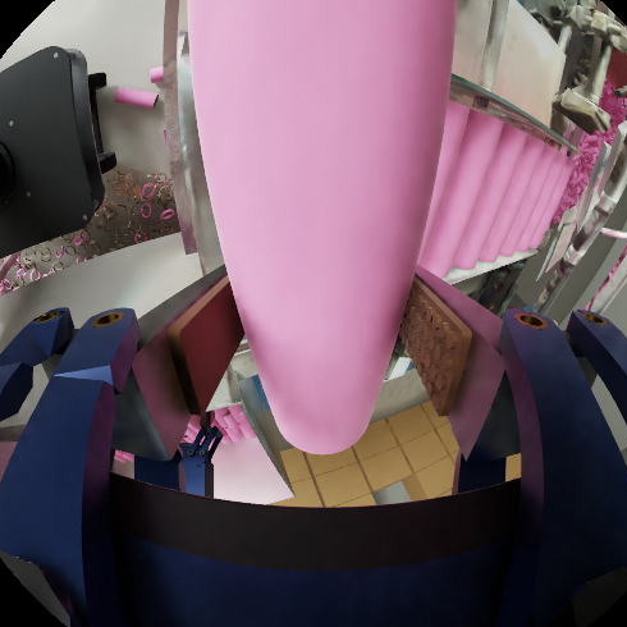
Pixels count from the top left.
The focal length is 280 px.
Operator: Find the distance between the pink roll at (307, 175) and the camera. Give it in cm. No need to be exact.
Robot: roughly 4 centimeters
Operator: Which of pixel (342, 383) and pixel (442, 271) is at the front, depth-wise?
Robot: pixel (342, 383)
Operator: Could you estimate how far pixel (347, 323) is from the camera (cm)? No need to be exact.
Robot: roughly 6 centimeters
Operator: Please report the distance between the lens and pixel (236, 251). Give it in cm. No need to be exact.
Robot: roughly 6 centimeters
